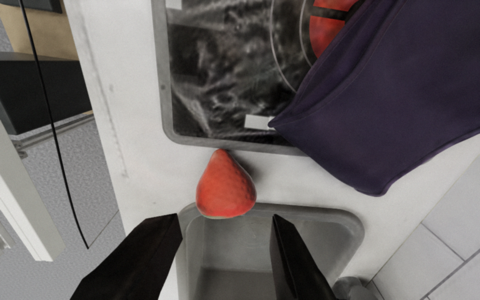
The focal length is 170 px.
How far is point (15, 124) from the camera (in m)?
0.40
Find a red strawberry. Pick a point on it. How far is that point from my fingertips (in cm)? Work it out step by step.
Where the fingertips would meet: pixel (224, 228), depth ≈ 9.5 cm
Red strawberry: pixel (224, 186), depth ≈ 9.7 cm
Forward = object depth − fingertip depth = 9.7 − 9.5 = 0.2 cm
Right of the fingertips ≈ 0.0 cm
Down from the fingertips ≈ -2.2 cm
Distance = √(forward² + right² + down²) = √(0.2² + 0.0² + (-2.2)²) = 2.2 cm
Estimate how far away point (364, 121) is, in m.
0.09
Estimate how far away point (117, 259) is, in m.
0.07
